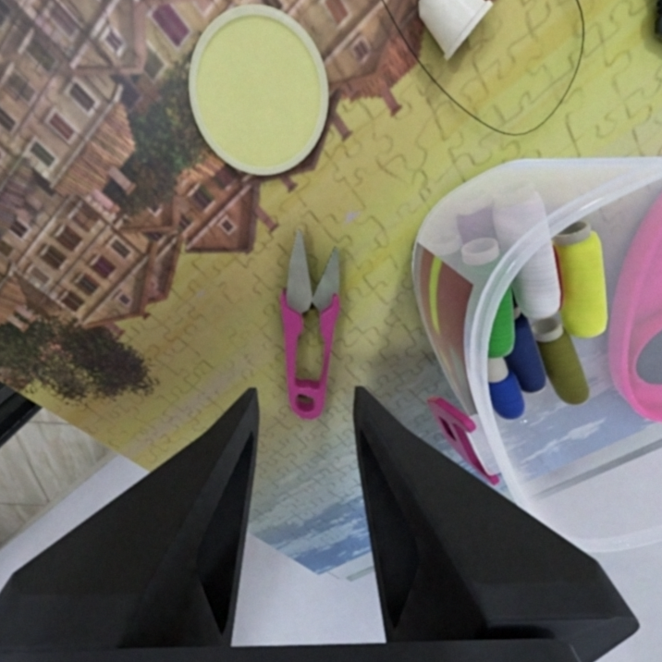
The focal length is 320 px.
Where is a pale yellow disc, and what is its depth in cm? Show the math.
Pixel: (236, 64)
Endpoints: (189, 89), (327, 89)
Size in pixels = 327 - 189 = 138 px
Real size: about 4.6 cm
Depth = focal length * real size / size in pixels = 320 * 4.6 / 138 = 10.7 cm
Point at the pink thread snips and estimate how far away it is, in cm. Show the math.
Pixel: (300, 285)
Endpoints: (283, 325), (334, 323)
Size in pixels = sqrt((334 - 283)^2 + (325 - 323)^2) = 51 px
Real size: about 2.3 cm
Depth = focal length * real size / size in pixels = 320 * 2.3 / 51 = 14.4 cm
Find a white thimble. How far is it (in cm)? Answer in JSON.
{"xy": [444, 6], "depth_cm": 9.3}
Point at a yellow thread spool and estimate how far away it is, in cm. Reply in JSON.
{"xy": [580, 280], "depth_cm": 12.7}
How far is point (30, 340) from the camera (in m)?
0.159
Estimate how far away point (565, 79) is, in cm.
11.1
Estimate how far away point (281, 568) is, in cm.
33.7
